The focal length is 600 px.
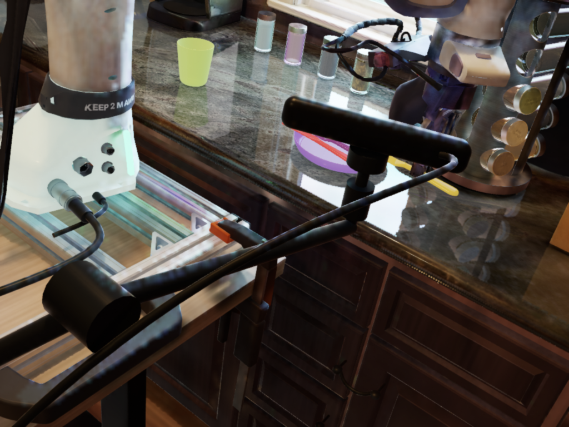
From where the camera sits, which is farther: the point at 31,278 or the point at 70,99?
the point at 70,99

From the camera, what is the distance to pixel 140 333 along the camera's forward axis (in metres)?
0.674

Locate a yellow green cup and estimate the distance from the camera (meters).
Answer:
(196, 58), 1.210 meters

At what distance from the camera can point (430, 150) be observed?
53.3 cm

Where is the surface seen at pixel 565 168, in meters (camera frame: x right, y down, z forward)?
(0.542, -0.087, 1.154)

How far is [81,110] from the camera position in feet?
2.625

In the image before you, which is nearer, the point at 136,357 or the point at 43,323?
the point at 43,323

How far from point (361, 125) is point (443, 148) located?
0.075m

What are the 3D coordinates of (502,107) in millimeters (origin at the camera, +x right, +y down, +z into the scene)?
(354, -173, 973)

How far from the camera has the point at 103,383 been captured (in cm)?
63.0

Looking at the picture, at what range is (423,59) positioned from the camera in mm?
827

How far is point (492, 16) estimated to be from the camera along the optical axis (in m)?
0.751

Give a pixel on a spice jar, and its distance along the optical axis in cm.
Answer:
(528, 103), 94.4 cm

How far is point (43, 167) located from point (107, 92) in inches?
5.17

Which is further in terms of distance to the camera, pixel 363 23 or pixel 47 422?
pixel 363 23

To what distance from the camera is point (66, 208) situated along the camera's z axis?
779mm

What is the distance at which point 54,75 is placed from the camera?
31.52 inches

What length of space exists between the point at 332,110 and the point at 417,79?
0.727 metres

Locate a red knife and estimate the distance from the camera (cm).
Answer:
(336, 153), 106.8 cm

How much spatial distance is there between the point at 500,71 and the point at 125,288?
569 mm
